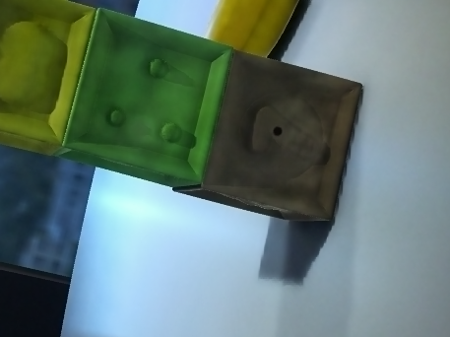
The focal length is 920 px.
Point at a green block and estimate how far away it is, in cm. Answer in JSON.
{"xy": [165, 103], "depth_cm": 34.5}
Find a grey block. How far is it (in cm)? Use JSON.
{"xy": [287, 117], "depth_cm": 35.3}
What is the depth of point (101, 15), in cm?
33.9
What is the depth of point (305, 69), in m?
0.352
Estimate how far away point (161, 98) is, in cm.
34.5
